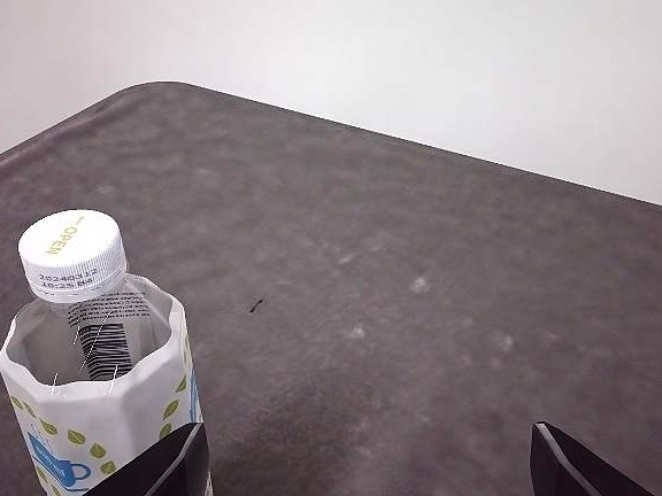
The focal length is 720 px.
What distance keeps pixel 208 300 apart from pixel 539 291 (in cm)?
23.8

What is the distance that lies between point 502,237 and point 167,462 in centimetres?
49.9

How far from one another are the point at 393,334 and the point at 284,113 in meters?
0.344

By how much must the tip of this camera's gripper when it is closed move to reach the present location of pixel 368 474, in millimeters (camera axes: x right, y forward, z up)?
(13, 273, -91)

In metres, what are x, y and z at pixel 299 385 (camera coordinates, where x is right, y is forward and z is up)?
(-0.020, 0.450, -0.086)

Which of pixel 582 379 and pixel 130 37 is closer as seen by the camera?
pixel 582 379

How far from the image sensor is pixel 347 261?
550mm

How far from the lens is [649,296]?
516mm

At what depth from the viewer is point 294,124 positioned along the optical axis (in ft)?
2.397

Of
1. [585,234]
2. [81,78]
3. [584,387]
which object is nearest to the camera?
[584,387]

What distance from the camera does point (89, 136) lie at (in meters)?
0.713

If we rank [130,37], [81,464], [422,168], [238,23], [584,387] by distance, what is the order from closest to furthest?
[81,464]
[584,387]
[422,168]
[238,23]
[130,37]

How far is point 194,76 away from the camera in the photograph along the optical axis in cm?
80.7

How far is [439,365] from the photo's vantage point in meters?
0.463

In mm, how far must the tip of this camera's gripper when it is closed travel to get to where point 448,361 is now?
351

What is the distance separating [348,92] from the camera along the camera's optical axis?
714mm

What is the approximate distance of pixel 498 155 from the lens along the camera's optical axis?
0.667 m

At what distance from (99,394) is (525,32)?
493 millimetres

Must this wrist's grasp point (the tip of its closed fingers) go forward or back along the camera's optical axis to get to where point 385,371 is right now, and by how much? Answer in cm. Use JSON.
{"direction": "forward", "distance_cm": 33.5}

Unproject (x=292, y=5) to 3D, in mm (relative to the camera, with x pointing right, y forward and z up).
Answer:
(-37, 695, 234)

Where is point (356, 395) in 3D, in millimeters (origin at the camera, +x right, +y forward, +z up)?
(16, 443, -91)

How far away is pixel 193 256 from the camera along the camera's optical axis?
0.556 m

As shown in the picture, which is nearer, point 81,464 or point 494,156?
point 81,464

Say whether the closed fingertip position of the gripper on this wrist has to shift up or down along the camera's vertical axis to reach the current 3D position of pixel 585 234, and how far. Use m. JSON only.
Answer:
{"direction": "up", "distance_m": 0.044}

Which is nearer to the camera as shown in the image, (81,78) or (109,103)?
(109,103)

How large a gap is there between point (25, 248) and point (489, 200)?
0.463m

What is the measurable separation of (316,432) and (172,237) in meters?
0.227
